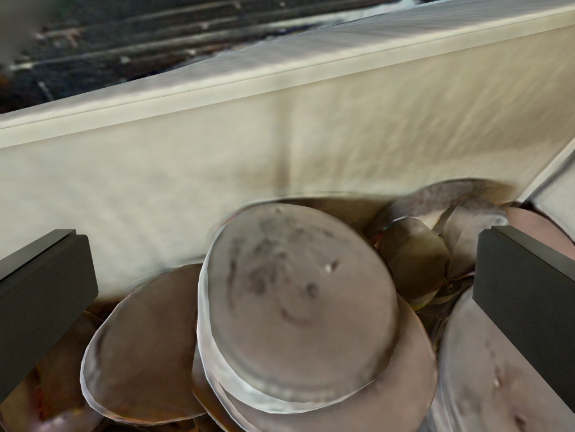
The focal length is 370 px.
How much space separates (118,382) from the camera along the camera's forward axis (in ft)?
0.370

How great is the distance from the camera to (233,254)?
111 mm

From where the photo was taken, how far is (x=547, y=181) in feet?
0.677

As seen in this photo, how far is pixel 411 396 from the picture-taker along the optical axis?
0.115 metres

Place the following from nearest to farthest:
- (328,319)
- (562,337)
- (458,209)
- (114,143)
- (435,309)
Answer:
1. (562,337)
2. (114,143)
3. (328,319)
4. (458,209)
5. (435,309)

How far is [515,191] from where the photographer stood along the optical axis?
8.21 inches

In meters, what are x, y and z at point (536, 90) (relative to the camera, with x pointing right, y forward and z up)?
(0.087, 0.129, 0.044)

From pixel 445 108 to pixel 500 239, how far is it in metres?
0.064

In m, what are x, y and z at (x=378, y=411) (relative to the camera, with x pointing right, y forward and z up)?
(0.027, 0.110, -0.058)

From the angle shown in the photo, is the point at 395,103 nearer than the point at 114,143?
No

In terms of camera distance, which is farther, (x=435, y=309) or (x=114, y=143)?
(x=435, y=309)

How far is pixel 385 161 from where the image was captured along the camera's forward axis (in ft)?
0.449

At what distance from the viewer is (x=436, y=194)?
0.171 metres

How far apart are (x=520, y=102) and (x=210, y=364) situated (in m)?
0.136

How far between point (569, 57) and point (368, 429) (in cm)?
13.1

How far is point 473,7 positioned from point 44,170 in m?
0.176

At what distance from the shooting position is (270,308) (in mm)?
104
